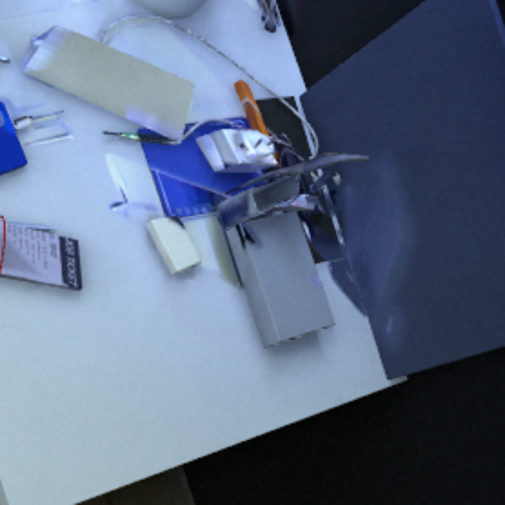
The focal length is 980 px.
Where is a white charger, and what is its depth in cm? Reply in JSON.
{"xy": [242, 153], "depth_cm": 111.3}
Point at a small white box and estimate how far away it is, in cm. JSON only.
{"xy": [173, 253], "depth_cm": 107.3}
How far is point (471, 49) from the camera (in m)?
1.005
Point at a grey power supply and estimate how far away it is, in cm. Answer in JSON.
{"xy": [277, 257], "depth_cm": 112.0}
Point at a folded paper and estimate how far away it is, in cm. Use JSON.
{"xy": [84, 75], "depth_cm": 105.5}
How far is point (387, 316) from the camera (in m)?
1.183
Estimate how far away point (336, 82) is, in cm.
117.7
